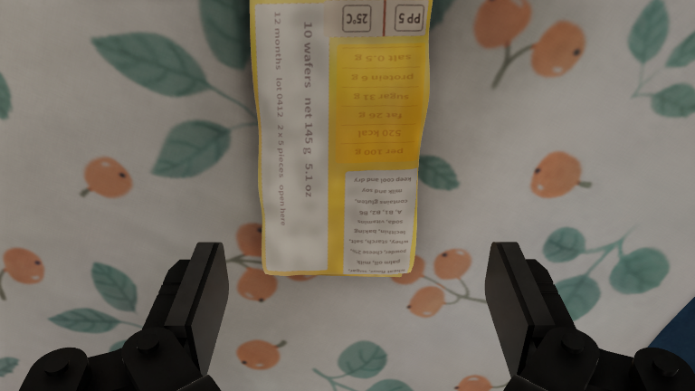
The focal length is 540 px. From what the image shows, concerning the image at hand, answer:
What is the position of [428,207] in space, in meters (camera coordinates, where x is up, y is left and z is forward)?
(-0.006, -0.041, 0.273)

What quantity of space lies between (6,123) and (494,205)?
235mm

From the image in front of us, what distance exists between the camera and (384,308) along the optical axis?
12.09 inches

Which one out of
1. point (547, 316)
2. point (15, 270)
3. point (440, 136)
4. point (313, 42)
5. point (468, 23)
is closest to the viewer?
point (547, 316)

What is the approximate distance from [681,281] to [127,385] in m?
0.291

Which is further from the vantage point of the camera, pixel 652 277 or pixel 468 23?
pixel 652 277

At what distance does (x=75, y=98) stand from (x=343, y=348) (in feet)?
0.647

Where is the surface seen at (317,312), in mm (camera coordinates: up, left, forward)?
(-67, 17, 309)

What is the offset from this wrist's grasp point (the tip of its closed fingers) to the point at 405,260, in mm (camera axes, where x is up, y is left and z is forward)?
(-12, -25, 87)

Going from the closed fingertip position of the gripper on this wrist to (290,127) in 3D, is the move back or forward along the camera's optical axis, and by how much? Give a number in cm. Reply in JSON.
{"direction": "forward", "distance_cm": 5.0}

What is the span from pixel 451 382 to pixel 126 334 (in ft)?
0.650

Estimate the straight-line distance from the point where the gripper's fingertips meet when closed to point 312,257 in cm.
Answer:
8.7

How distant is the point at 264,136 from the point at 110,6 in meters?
0.082

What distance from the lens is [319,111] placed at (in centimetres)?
21.9

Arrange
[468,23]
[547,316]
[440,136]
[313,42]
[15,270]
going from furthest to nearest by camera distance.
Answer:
[15,270]
[440,136]
[468,23]
[313,42]
[547,316]

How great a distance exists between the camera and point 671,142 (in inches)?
10.03

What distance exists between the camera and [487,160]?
260 mm

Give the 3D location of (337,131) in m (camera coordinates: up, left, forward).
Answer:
(0.026, 0.004, 0.223)

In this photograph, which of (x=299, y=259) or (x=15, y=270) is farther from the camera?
(x=15, y=270)

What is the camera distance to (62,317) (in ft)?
1.019

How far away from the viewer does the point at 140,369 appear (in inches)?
4.67

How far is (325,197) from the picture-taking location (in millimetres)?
239

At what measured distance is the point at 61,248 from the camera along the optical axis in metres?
0.286

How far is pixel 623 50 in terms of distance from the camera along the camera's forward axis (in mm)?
233

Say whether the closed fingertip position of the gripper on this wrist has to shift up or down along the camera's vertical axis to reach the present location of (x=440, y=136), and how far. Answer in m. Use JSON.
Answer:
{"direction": "up", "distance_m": 0.047}

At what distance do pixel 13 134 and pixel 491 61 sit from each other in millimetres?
221

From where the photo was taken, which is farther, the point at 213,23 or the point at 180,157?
the point at 180,157
